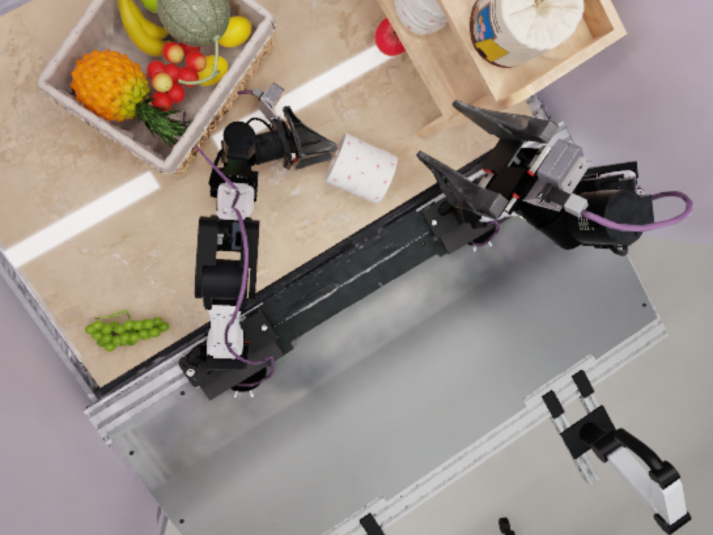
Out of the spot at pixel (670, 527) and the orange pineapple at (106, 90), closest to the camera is the orange pineapple at (106, 90).
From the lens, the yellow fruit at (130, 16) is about 999 mm away.
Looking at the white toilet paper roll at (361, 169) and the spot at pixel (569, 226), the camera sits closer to the spot at pixel (569, 226).
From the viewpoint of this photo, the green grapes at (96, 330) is 1167 mm away.
